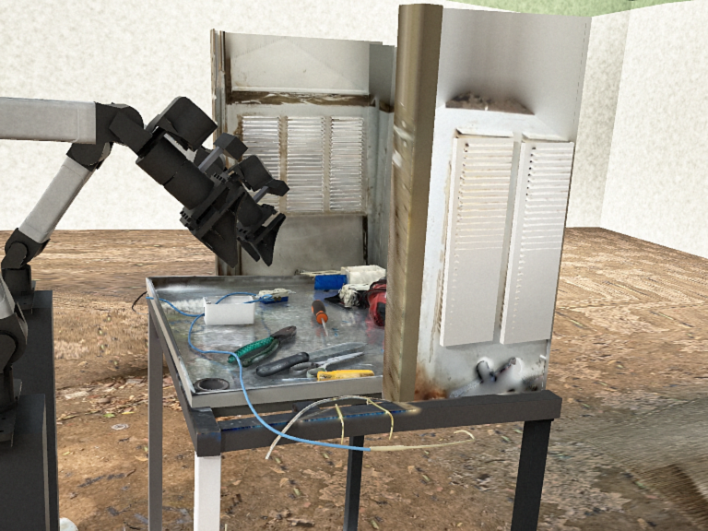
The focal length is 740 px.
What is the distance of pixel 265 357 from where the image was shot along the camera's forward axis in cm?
137.2

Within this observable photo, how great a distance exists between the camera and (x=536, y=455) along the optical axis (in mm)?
1303

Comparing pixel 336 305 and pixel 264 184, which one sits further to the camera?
pixel 336 305

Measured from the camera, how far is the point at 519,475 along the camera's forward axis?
1.335 m

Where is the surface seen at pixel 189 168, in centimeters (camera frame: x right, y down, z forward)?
(-24.1, -14.2, 108.1)

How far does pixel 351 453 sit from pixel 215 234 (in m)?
1.225

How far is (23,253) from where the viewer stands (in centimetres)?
157.2

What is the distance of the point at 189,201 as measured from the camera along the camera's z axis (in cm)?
109.1

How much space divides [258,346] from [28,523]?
1.634 feet

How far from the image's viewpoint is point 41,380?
5.330 ft

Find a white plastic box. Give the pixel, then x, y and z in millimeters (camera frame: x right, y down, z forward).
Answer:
(231, 306), at (-255, 86, 1540)

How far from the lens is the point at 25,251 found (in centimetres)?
157.1

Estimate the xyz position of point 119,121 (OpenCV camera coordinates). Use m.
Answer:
(-0.323, -0.199, 1.016)

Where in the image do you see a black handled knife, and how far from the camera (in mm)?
[271, 370], 1282 mm

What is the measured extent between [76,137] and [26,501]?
20.62 inches

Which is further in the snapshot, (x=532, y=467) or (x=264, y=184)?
(x=264, y=184)

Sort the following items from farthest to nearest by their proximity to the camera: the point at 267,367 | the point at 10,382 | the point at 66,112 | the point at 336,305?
the point at 336,305
the point at 267,367
the point at 10,382
the point at 66,112

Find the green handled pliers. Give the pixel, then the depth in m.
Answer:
(291, 333), 1.480 m

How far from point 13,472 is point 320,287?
93.9 centimetres

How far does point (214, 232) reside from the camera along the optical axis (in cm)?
108.1
